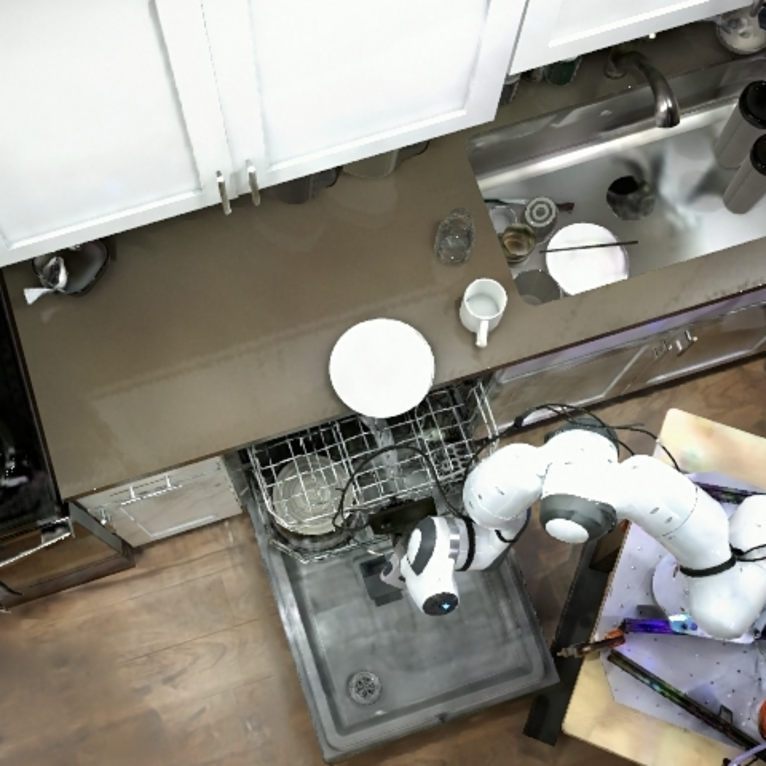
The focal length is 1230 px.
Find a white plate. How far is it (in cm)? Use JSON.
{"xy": [369, 361], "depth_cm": 242.0}
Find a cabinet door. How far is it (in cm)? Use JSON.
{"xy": [757, 337], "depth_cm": 309.5}
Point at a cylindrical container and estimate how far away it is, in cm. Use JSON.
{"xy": [757, 169], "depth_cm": 253.3}
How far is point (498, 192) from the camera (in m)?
2.776
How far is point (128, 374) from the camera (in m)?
2.455
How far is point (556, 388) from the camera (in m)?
2.924
